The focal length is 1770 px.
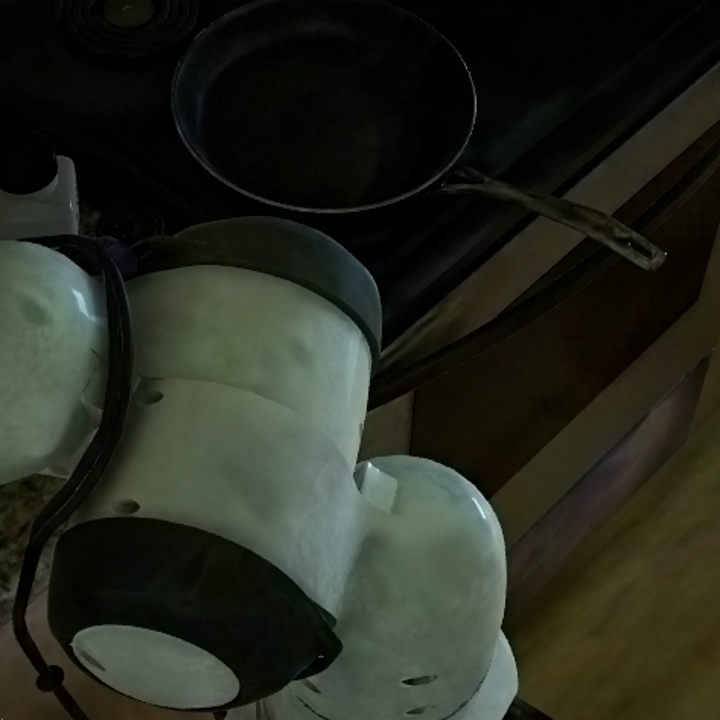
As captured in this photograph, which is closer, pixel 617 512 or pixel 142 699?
pixel 142 699

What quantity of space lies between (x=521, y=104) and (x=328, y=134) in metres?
0.195

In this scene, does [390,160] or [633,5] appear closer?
[390,160]

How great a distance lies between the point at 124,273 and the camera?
733 millimetres

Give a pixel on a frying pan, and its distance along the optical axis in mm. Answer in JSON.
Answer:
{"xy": [256, 117], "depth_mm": 1623}

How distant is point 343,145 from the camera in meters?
1.609

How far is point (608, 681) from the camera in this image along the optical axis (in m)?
2.382

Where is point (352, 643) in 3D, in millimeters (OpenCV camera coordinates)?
(-3, 121, 755)

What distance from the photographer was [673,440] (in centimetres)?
249.8

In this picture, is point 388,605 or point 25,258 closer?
point 25,258

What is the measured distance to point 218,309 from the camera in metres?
0.722

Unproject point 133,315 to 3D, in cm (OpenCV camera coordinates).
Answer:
(-9.3, -1.8, 72.5)

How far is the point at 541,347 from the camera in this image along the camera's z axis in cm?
184.1

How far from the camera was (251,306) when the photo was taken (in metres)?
0.725

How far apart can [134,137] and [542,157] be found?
1.233 feet

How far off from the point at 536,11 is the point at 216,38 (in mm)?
332

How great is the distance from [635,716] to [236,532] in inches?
69.94

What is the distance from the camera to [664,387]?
2296mm
